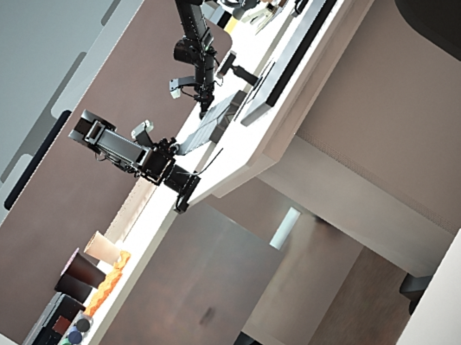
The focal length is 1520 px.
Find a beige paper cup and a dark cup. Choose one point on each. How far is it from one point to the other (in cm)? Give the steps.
Beige paper cup: at (105, 255), depth ≈ 437.3 cm
Dark cup: at (90, 277), depth ≈ 437.1 cm
Gap across the image ≈ 7.8 cm
Depth gap = 437.3 - 437.1 = 0.2 cm
Total distance = √(gap across the image² + depth gap²) = √(7.8² + 0.2²) = 7.8 cm
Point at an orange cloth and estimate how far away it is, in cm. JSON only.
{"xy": [101, 294], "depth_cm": 412.8}
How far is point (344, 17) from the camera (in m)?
3.18
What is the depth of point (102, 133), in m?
3.94
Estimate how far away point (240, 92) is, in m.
4.08
